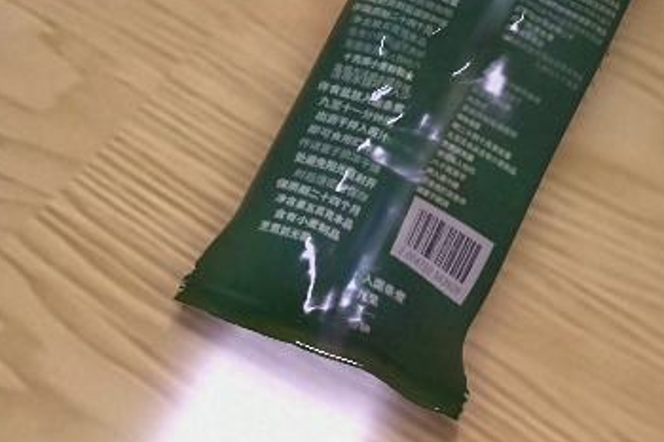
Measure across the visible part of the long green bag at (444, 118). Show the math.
True size ≈ 8.3 cm
Edges: (315, 62), (549, 164)
Size in the image = √((549 - 315)² + (164 - 62)²) = 255 px
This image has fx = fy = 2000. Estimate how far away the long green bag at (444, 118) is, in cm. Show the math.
Depth = focal length · true size / size in the image = 2000 · 8.3 / 255 = 65.1 cm
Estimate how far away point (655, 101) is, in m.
0.674
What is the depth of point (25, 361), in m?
0.621
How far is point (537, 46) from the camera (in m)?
0.653
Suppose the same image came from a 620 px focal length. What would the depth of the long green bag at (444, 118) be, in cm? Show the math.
Depth = focal length · true size / size in the image = 620 · 8.3 / 255 = 20.2 cm
